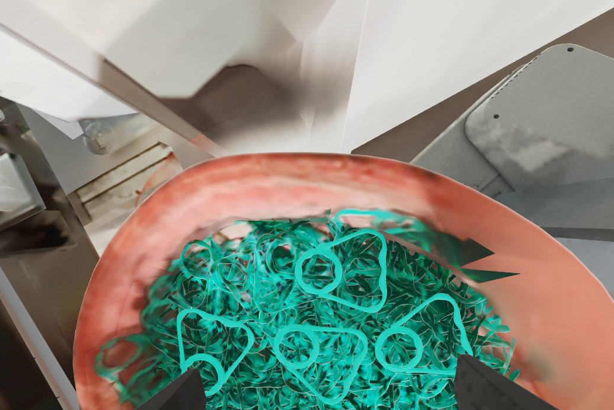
Operator: Does the red container at 589,380 lie closer than 30 cm to the tips of the claw? Answer in JSON.
Robot: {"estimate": true}
Operator: Say whether the green carry ring at 337,262 is less than 8 cm from the pincer tips. Answer in JSON.
Robot: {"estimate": false}
Operator: teleop check: sideways distance from claw to the point at 109,389? [centimetres] A rough figure will do. Answer in JSON. Positive means right.
Robot: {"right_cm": -17}
Operator: What's the remaining forward stroke to the point at 109,389? [centimetres] A rough figure will do. Answer in JSON.
Robot: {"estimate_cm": 13}
Operator: Work out how much the end effector should move sideways and vertically to point at the point at 301,408. [centimetres] A rough figure will do. Answer in JSON. Use signs: + is right and up.
Robot: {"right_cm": -1, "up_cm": -16}
Operator: Find the depth of the point at 301,408. [centimetres] A rough figure will do. Answer in JSON.
Robot: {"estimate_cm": 29}
